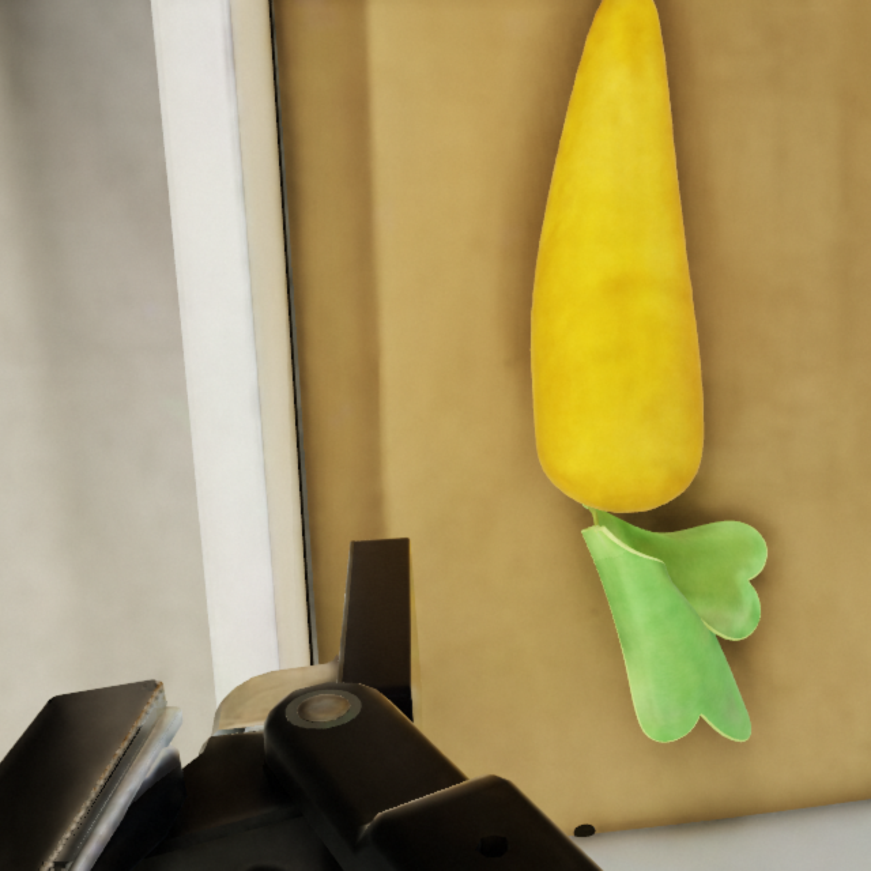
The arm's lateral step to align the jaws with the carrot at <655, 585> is 2.2 cm to the right.
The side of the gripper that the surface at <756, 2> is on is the right.
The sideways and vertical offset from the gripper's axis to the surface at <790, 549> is 6.4 cm to the right and 6.6 cm down.
